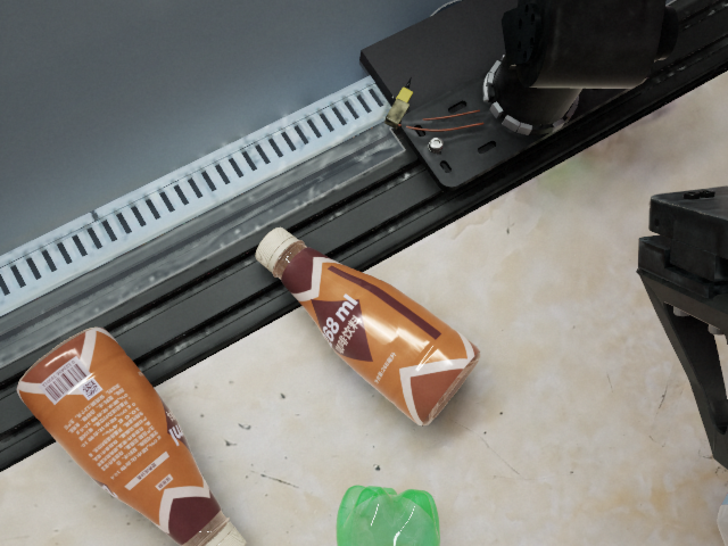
The brown plastic bottle @ column 75, row 408 appears at a camera distance of 39.5 centimeters.
The spot at pixel column 208, row 464 is at a depth of 45.2 centimeters.
Along the camera's viewing axis, the spot at pixel column 604, row 420 is 48.5 centimeters out.
Between the spot at pixel column 660, row 439 and the spot at pixel column 159, row 506, the nearer to the camera turns out to be the spot at pixel column 159, row 506.
From where the picture was taken, the spot at pixel column 598, row 189 is about 54.0 centimeters away.
Judging by eye, the spot at pixel column 610, row 354 is 50.0 centimeters from the camera.
